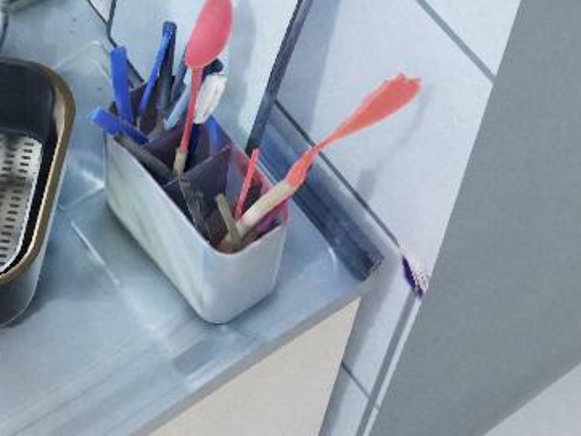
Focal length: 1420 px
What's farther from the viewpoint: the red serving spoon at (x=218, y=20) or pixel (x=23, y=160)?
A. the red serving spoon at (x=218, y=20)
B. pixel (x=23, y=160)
B
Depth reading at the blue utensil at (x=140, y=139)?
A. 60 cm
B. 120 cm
B
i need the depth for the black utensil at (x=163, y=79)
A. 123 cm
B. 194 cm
A
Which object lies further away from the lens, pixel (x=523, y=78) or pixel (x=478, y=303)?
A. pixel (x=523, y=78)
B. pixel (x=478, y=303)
B
